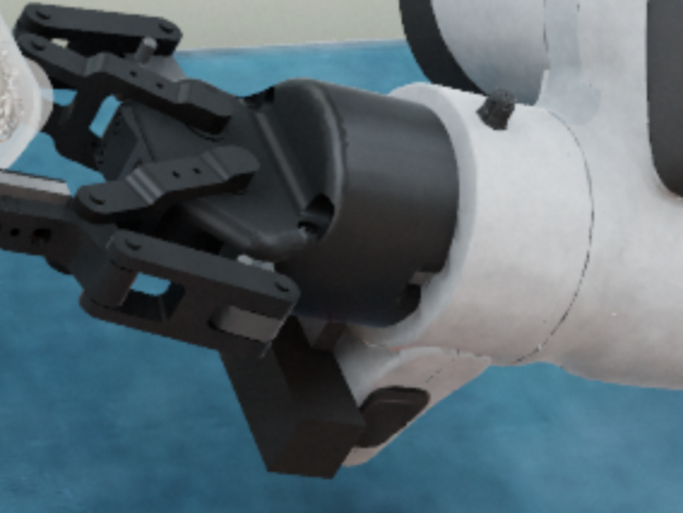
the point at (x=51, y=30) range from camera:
737mm
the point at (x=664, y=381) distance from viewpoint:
818mm
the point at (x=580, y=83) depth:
798mm
